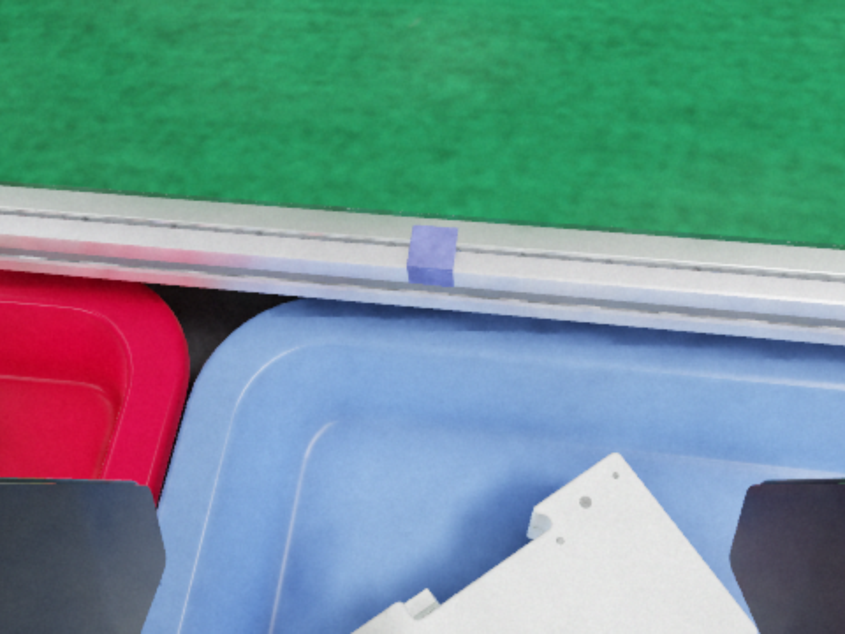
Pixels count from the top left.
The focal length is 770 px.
Question: Depth of the spot at pixel (682, 296) from the viewer (centimeters)? Leave out the unit.
Answer: 16.7

Question: Robot self-check: advance 23 centimetres in gripper direction; still short of the spot at pixel (238, 69)?
Answer: No.

Question: By how much should the gripper move forward to bring its tips level with the spot at pixel (430, 381) (centimeters)? Leave out the unit.
Answer: 10.7

Question: Aligning with the spot at pixel (238, 69). Lateral correction? Vertical correction (centimeters)? Leave out the unit. Use signs: + is right and up.
Answer: (-5.0, 1.9)

Question: The spot at pixel (682, 296) is on the left or the right of the end effector?
Answer: right

